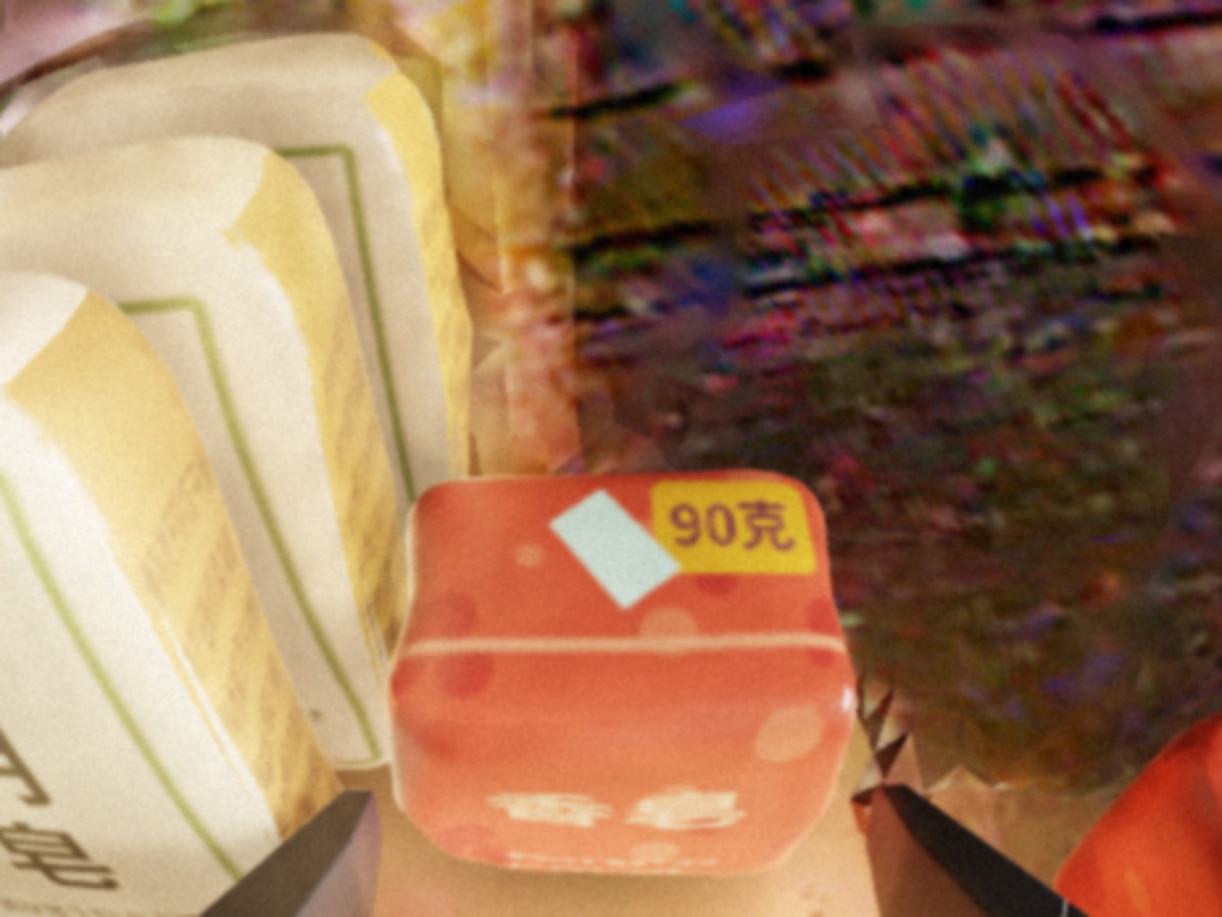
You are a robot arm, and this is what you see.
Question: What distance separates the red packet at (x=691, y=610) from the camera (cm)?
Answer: 12.2cm

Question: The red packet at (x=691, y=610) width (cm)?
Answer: 6.2cm

